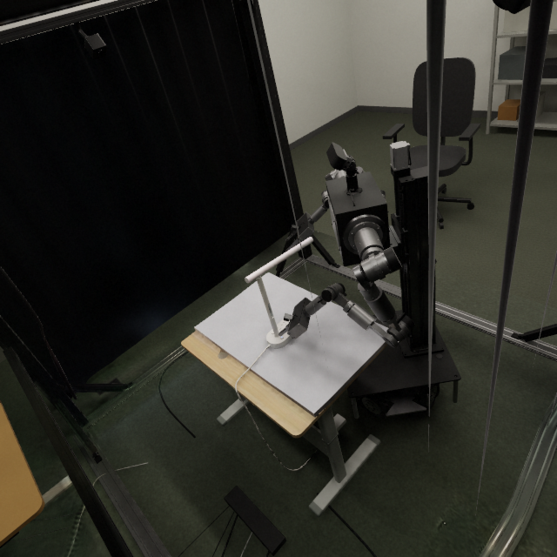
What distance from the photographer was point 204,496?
2.004 m

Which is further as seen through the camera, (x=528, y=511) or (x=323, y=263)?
(x=323, y=263)

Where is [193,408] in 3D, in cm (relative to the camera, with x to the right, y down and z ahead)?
(-49.8, 76.3, 244.2)

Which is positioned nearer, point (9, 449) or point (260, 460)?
point (9, 449)

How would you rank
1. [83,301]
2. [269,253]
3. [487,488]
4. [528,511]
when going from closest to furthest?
1. [528,511]
2. [487,488]
3. [83,301]
4. [269,253]

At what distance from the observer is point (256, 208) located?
9.737 feet

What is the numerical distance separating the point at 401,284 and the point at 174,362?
63.93 inches

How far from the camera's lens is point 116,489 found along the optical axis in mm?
2117

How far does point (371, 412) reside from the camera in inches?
83.71

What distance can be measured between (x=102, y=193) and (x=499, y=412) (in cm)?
229.6

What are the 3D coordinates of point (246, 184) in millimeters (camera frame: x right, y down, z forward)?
(-217, -638, 2839)

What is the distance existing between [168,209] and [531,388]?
7.202 ft

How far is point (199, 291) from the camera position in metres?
2.873

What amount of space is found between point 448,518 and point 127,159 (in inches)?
90.18

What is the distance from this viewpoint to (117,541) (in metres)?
1.170

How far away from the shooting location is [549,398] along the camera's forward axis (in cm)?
200.6

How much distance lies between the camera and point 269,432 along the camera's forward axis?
2200 millimetres

